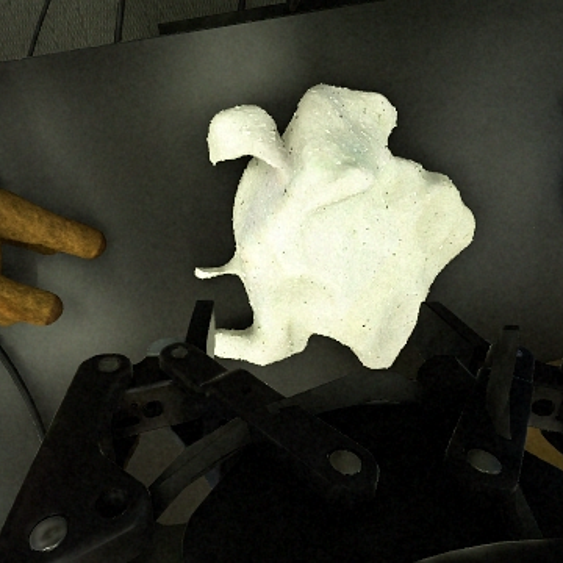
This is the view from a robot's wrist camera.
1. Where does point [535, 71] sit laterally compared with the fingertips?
7.7 inches right
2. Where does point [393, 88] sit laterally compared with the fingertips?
3.4 inches right
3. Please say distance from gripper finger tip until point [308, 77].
8.1 inches
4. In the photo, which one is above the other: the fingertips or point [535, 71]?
point [535, 71]
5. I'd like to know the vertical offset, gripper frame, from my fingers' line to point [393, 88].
4.0 inches up
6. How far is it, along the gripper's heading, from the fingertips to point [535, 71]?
6.8 inches
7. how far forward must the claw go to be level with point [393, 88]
6.8 inches
